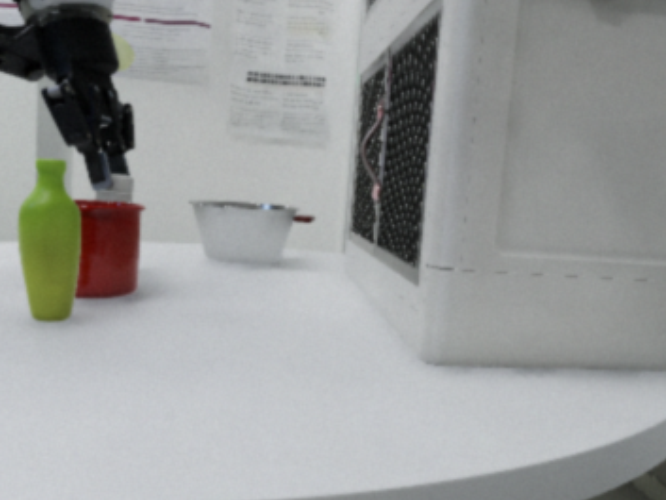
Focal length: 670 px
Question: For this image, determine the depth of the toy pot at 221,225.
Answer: Looks like 89.8 cm.

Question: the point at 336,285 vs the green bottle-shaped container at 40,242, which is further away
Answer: The point at 336,285 is the farther one.

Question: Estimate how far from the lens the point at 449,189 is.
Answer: Looks like 43.9 cm.

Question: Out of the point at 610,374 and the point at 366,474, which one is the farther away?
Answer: the point at 610,374

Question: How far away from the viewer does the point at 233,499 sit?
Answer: Roughly 25.0 cm.

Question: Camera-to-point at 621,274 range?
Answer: Approximately 45.4 cm.

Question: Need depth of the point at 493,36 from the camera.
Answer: It's 42.9 cm away.

